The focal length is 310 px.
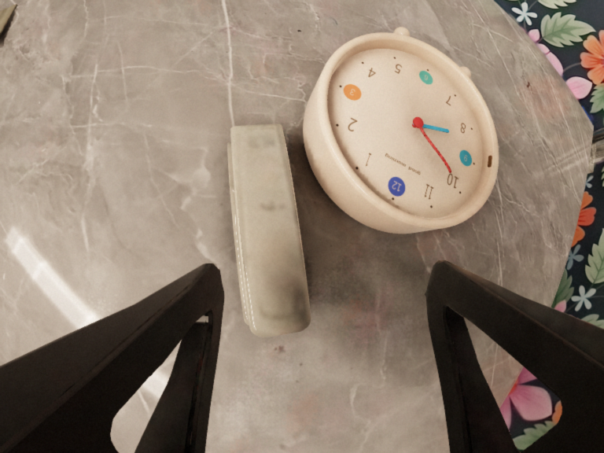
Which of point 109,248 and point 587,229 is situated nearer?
point 109,248

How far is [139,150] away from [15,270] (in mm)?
117

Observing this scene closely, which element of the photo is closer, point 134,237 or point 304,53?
point 134,237

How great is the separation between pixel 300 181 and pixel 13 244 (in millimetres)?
193

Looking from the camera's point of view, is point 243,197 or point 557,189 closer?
point 243,197

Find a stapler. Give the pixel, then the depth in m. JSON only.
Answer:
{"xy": [287, 302], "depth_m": 0.122}

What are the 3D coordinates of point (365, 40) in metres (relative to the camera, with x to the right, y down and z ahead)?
(0.037, -0.109, 0.154)

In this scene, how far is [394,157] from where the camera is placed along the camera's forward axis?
161 mm

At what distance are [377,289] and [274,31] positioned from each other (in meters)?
0.19

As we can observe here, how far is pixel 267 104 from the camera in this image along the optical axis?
178 mm

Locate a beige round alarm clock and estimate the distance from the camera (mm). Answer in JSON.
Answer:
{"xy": [392, 147], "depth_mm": 161}

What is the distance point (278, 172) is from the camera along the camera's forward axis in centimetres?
13.5

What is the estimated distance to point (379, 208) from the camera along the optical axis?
5.68 inches

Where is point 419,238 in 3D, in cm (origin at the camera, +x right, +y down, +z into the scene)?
(7.6, 0.8, 18.9)

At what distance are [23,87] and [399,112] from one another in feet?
0.87

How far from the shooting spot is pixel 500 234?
0.677ft

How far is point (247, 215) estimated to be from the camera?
12.6cm

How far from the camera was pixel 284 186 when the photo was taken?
5.23 inches

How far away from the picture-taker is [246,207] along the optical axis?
127mm
